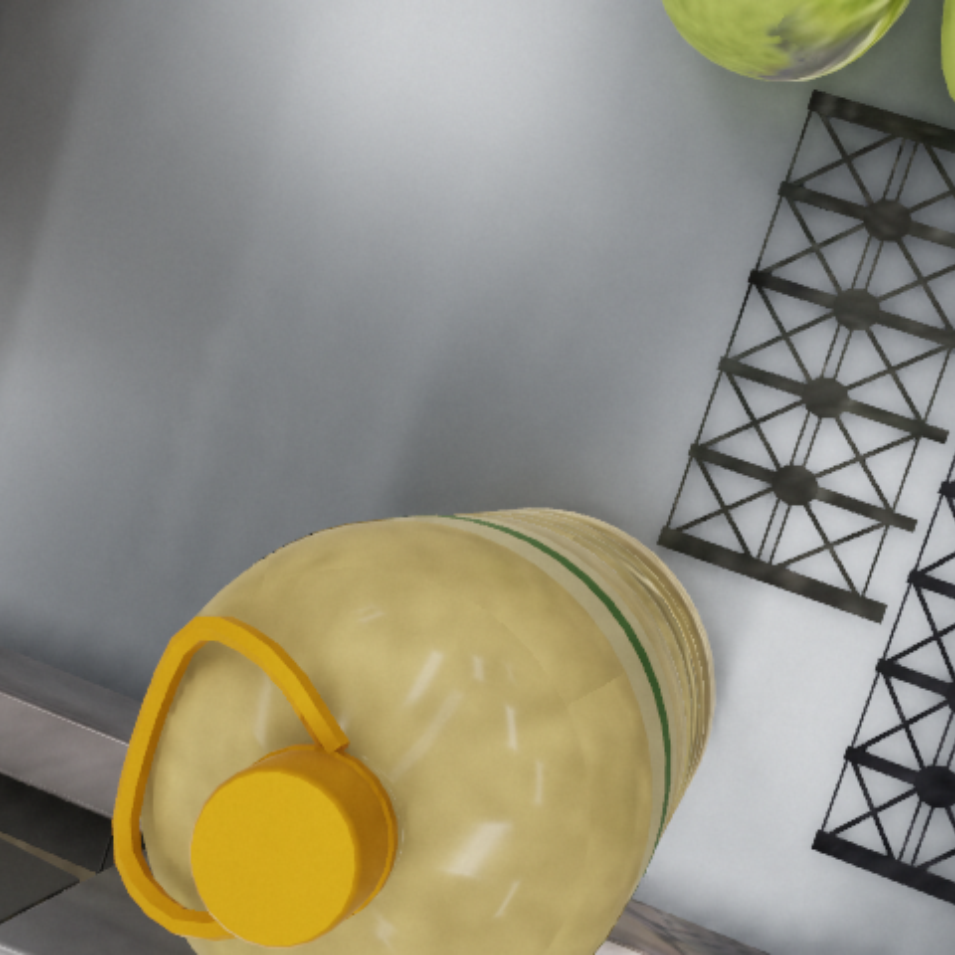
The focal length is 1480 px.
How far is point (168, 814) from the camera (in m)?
0.43
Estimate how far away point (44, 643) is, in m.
0.77
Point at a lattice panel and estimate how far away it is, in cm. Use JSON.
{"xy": [828, 396], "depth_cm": 68.5}
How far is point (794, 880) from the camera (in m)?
0.69
